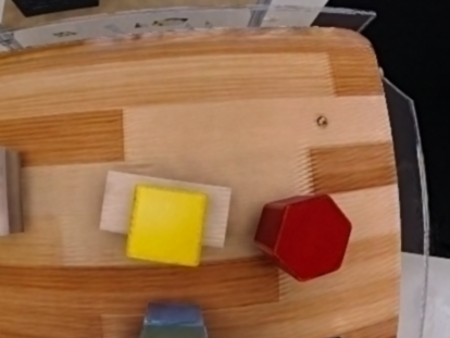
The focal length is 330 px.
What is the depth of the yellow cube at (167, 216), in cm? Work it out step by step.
Real size ≈ 2.9 cm
Edges: (161, 262), (171, 189)
Apparent size = √((171 - 161)² + (262 - 189)²) = 74 px
Depth = focal length × real size / apparent size = 330 × 2.9 / 74 = 12.9 cm
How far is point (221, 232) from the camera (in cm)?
15.4
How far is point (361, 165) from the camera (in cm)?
18.8
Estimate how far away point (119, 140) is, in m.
0.19
